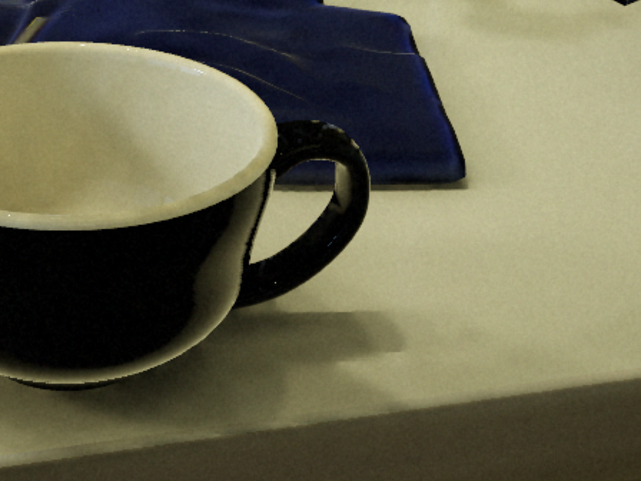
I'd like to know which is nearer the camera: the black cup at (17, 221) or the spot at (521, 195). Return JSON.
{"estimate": "black cup at (17, 221)"}
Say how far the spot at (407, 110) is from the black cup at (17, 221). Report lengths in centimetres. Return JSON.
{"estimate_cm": 21.9}
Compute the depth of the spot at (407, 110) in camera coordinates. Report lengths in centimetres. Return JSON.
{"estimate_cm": 57.7}
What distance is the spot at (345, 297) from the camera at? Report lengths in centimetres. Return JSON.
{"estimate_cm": 49.1}
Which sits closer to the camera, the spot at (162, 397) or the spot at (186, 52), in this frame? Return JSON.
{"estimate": "spot at (162, 397)"}
